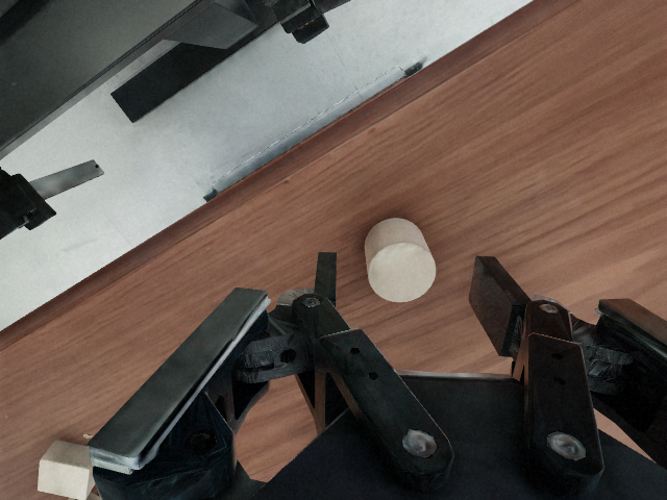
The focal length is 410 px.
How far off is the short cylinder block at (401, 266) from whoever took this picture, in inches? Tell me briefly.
Roughly 6.7 in from the viewpoint.
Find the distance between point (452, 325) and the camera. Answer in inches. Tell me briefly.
Close to 8.6 in.
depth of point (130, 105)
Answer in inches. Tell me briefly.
It's 33.6 in away.
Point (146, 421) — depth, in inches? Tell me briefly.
Depth: 2.9 in.
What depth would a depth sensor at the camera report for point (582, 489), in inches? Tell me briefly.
Maybe 2.6 in.
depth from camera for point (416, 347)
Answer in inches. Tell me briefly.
8.8 in, roughly.
